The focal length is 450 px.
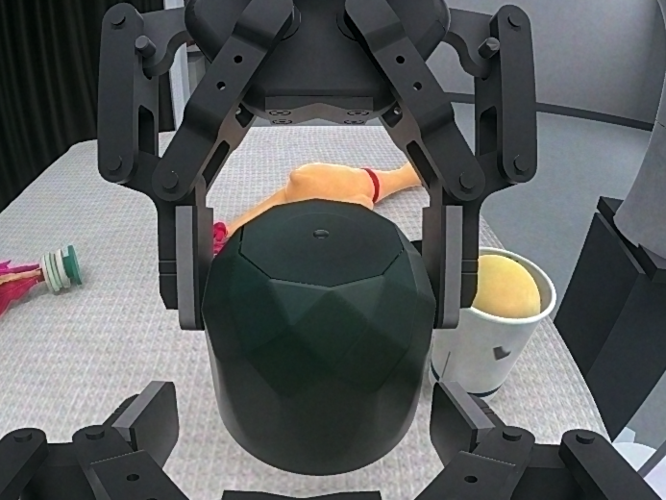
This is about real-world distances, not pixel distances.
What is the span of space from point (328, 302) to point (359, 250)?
0.020m

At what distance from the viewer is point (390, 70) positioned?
118 millimetres

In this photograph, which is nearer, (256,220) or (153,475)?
(153,475)

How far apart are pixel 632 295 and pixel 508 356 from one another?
0.316 metres

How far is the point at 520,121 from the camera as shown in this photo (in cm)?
12.5

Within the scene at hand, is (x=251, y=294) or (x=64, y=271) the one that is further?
(x=64, y=271)

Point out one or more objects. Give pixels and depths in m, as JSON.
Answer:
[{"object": "dark green cup", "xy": [312, 354], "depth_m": 0.105}]

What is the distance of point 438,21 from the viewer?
12.4 cm

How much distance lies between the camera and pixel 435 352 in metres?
0.278

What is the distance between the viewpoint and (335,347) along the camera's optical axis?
0.344ft

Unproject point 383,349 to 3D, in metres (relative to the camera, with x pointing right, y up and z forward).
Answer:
(0.013, -0.025, 0.109)

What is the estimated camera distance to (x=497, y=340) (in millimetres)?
235

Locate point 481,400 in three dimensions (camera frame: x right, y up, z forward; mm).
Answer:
(47, -46, 129)

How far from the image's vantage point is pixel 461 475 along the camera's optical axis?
7.2cm

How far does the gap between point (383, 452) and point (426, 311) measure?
2.02 inches

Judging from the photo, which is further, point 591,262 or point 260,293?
point 591,262

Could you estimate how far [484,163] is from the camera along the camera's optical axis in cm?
13.1

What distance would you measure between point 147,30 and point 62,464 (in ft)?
0.424
